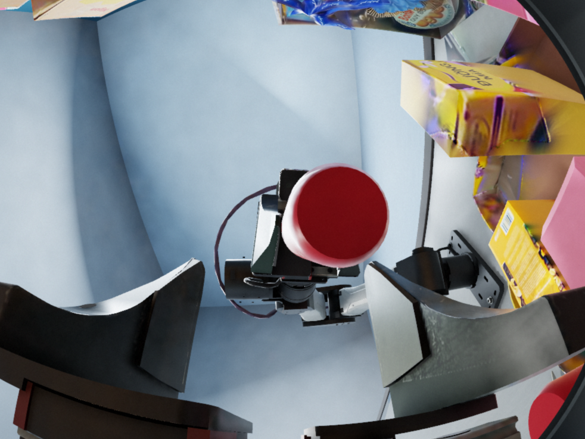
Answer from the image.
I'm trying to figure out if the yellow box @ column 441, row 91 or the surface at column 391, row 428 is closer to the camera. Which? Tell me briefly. It's the surface at column 391, row 428.
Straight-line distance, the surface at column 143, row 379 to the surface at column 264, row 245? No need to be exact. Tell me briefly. The distance is about 19 centimetres.
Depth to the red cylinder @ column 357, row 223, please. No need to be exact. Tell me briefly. Approximately 15 centimetres.
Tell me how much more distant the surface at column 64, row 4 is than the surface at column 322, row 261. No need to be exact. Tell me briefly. by 13 centimetres
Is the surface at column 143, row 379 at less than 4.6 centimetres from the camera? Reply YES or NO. NO.
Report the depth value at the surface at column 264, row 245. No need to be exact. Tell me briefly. That's 26 centimetres.
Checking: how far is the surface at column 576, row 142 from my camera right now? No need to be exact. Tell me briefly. It's roughly 16 centimetres from the lens.
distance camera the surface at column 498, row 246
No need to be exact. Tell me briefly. Its depth is about 24 centimetres.
